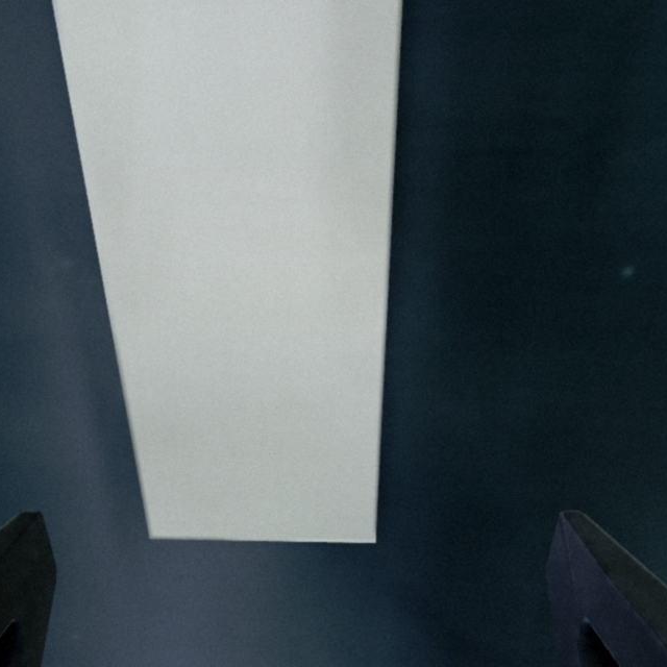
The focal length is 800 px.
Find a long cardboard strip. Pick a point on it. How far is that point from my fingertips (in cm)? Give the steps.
Where the fingertips would meet: pixel (301, 539), depth ≈ 12.0 cm
Long cardboard strip: pixel (268, 169), depth ≈ 13.2 cm
Ahead = object depth - fingertip depth = 13.2 - 12.0 = 1.2 cm
Right of the fingertips ≈ -0.6 cm
Down from the fingertips ≈ -5.8 cm
Total distance = √(ahead² + right² + down²) = √(1.2² + (-0.6)² + (-5.8)²) = 6.0 cm
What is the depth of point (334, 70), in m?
0.123
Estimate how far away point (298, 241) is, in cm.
14.0
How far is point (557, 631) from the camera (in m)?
0.117
